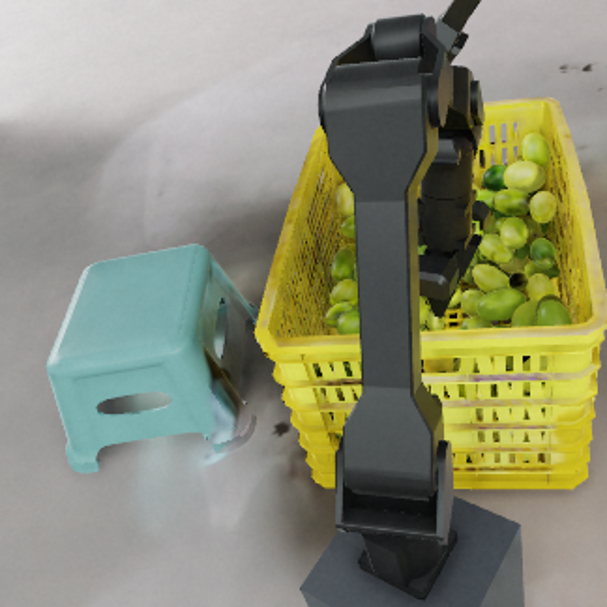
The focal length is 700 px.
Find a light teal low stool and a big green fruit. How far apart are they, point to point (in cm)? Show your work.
Light teal low stool: at (178, 295), depth ≈ 96.4 cm
Big green fruit: at (506, 304), depth ≈ 96.2 cm
Offset in the image plane ≈ 45.4 cm
Depth offset = 96.4 - 96.2 = 0.2 cm
Total distance = √(offset in the image plane² + depth offset²) = √(45.4² + 0.2²) = 45.4 cm
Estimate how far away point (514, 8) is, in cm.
195.5
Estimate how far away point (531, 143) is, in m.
0.99
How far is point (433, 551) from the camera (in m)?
0.56
